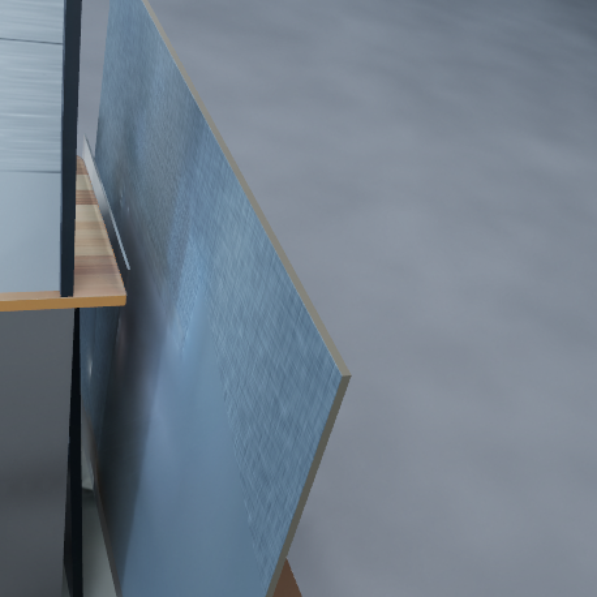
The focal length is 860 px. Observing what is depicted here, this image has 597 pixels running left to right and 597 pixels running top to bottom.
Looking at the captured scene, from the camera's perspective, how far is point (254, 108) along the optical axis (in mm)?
2412

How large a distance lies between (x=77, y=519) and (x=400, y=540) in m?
0.523

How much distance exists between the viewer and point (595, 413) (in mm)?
1630

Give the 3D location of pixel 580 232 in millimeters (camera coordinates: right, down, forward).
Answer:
(752, -174, 2233)

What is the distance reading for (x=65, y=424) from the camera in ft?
2.901

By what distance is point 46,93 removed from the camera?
680 millimetres

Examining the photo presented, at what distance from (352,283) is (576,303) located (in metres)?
0.545

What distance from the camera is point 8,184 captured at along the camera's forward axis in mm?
716

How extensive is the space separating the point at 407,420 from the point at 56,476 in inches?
29.11

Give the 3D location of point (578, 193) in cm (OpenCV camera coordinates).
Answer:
(80.7, -30.0, 242.3)

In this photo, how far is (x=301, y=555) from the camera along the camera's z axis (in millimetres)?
1235

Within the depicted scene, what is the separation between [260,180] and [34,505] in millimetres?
1276

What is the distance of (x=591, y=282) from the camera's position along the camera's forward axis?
2036 millimetres

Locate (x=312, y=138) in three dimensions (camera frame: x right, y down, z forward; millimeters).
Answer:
(43, -425, 2340)

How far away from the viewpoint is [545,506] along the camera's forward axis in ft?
4.608

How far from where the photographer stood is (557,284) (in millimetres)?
1994
